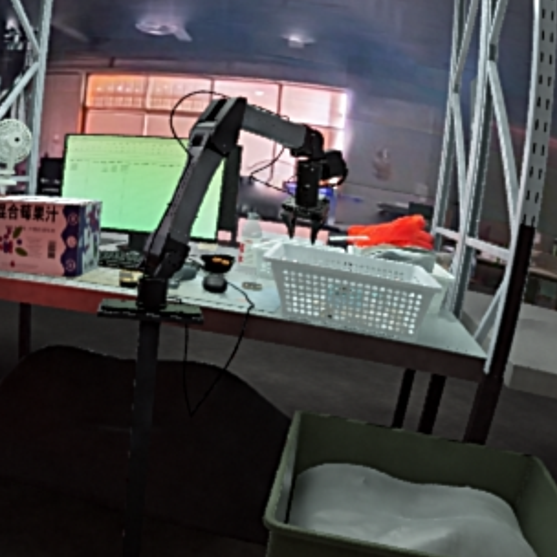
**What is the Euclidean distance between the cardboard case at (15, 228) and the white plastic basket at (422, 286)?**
Roughly 99 centimeters

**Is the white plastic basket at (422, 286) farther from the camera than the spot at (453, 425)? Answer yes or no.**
No

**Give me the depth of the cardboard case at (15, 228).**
Roughly 137 centimeters

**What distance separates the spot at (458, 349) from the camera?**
Roughly 126 centimeters

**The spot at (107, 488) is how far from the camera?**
Roughly 163 centimeters

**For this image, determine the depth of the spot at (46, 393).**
Roughly 178 centimeters

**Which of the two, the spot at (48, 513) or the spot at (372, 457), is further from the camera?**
The spot at (48, 513)

